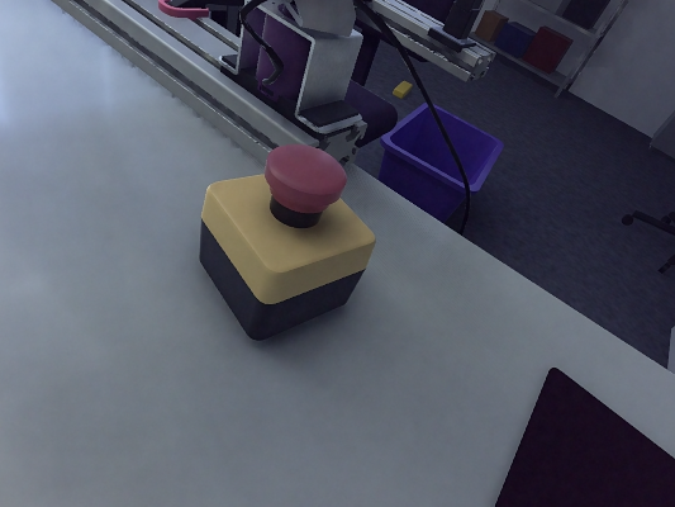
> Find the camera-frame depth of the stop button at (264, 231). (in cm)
~20.9 centimeters
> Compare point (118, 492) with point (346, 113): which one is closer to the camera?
Point (118, 492)
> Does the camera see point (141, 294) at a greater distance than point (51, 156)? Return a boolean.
False
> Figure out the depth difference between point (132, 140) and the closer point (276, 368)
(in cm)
~9.8 centimeters
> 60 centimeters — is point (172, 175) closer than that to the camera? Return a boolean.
True
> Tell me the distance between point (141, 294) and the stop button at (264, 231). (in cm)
~8.1 centimeters
